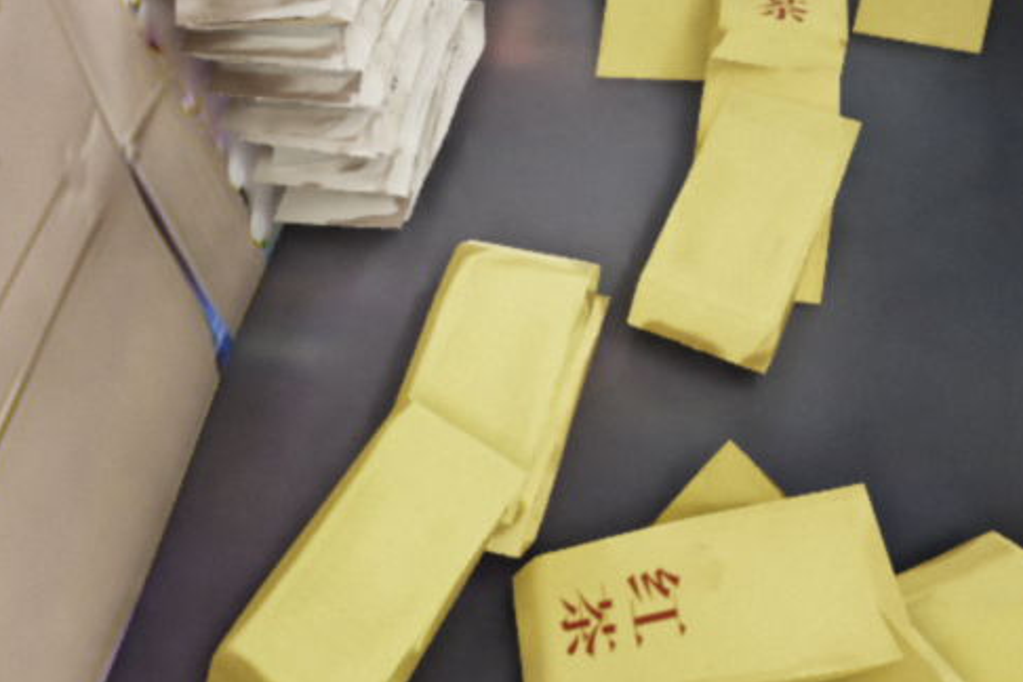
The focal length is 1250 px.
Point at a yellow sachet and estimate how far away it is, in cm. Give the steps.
Location: (363, 577)
Endpoints: (295, 542), (435, 631)
Size in the image = sqrt((435 - 295)^2 + (631 - 542)^2) = 166 px
Actual size ≈ 5.7 cm
Distance = focal length * actual size / size in the image = 1250 * 5.7 / 166 = 42.9 cm
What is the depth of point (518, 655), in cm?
42.9
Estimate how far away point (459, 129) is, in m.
0.589
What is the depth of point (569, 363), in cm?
48.6
